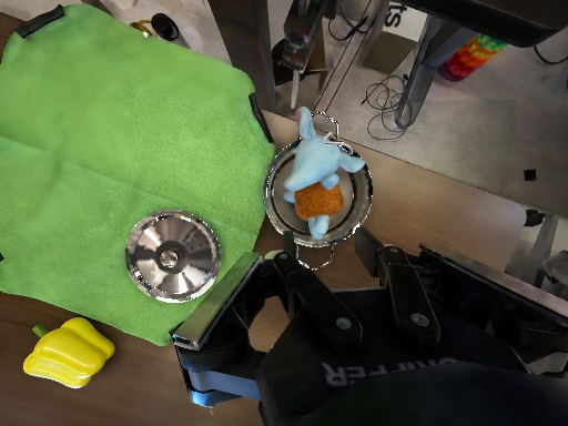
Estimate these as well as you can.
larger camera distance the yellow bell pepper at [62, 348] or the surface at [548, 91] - The surface at [548, 91]
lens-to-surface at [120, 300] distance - 0.23 m
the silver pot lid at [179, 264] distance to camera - 0.22 m
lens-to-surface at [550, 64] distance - 0.87 m
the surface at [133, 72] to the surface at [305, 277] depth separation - 0.11 m
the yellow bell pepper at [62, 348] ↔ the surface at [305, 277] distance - 0.25 m
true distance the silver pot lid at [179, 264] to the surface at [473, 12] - 0.31 m
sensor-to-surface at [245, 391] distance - 0.07 m
